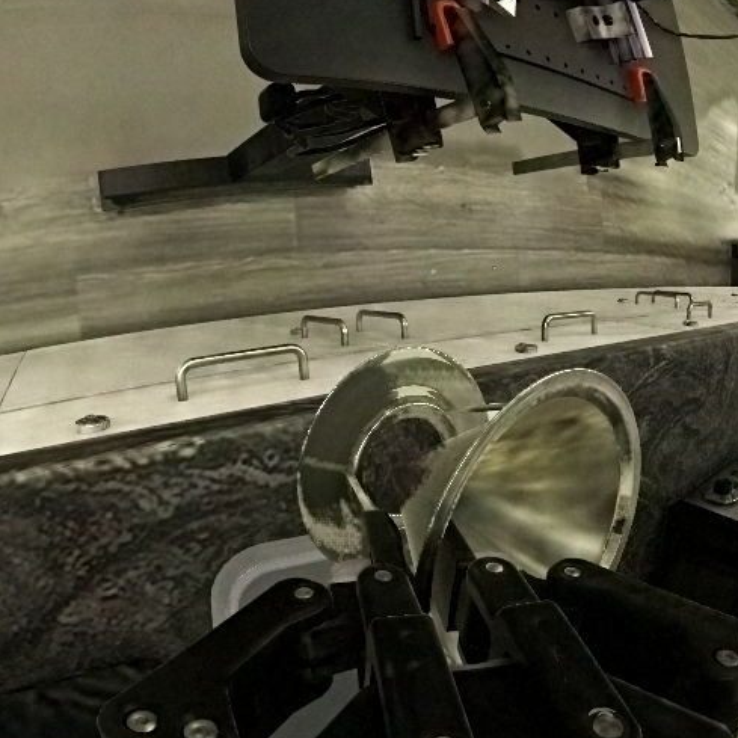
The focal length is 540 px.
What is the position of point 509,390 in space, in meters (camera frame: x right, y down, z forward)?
(0.100, 0.014, 0.380)

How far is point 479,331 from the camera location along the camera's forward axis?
0.680 metres

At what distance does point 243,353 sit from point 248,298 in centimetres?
79.6

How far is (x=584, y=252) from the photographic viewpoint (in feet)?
5.880

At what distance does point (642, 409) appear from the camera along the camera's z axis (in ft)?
1.625

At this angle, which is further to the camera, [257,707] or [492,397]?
[492,397]

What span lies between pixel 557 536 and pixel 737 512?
0.493 metres

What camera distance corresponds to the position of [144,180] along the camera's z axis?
94.8cm

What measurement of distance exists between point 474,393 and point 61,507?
20.4cm

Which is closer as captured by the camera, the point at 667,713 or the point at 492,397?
the point at 667,713

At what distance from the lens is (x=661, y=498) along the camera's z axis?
559 mm

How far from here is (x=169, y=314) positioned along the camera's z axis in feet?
3.536

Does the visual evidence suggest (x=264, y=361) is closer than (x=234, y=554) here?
No

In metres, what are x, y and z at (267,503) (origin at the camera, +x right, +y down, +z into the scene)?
(-0.055, 0.074, 0.289)

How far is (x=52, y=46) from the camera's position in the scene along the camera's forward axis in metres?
0.849

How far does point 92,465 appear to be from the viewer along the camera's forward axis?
236 mm

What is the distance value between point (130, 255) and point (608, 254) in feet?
5.361
